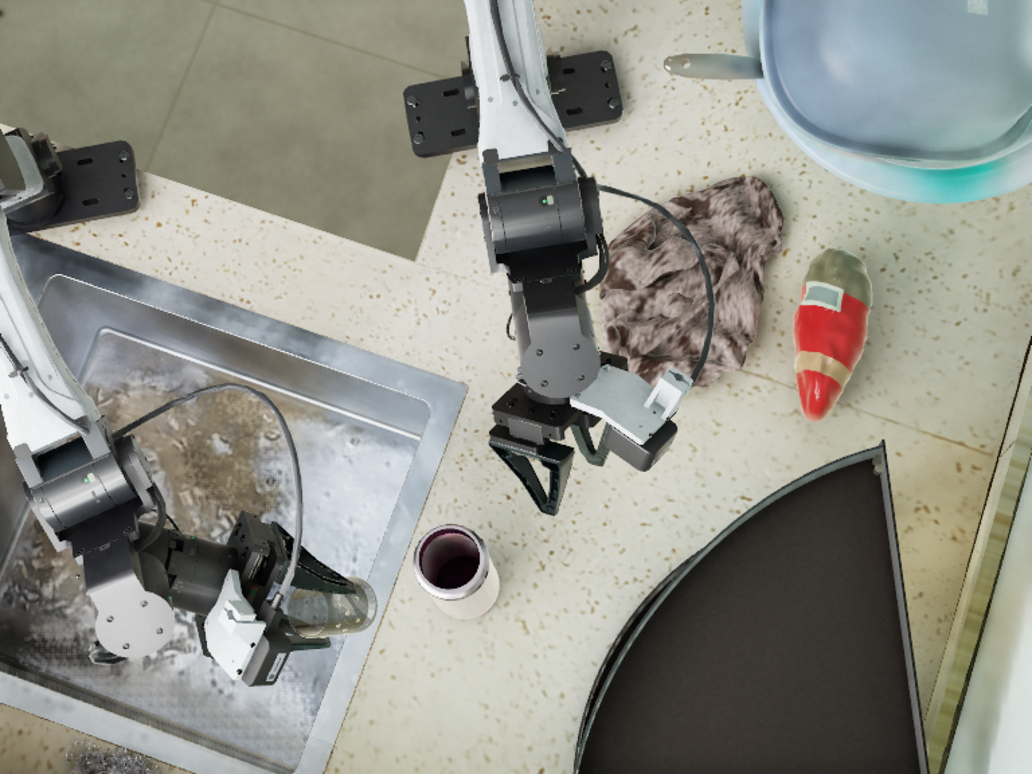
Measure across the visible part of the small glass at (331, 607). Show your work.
True size ~ 7.3 cm
Edges: (287, 613), (377, 601)
Size in the image = sqrt((377 - 287)**2 + (613 - 601)**2) = 91 px
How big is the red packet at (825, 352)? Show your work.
True size ~ 15.6 cm
Edges: (814, 421), (842, 250)
Size in the image = sqrt((842 - 814)**2 + (421 - 250)**2) = 173 px
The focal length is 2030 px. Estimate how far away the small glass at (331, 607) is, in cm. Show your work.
Depth = focal length * true size / size in the image = 2030 * 7.3 / 91 = 162.8 cm
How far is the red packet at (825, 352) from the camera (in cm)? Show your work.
Depth = focal length * true size / size in the image = 2030 * 15.6 / 173 = 183.1 cm
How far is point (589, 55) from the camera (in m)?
1.906
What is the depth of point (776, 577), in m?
1.519
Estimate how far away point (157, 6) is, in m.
2.803
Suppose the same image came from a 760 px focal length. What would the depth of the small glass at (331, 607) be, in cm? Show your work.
Depth = focal length * true size / size in the image = 760 * 7.3 / 91 = 61.0 cm
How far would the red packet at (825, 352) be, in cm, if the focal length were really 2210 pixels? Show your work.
Depth = focal length * true size / size in the image = 2210 * 15.6 / 173 = 199.3 cm
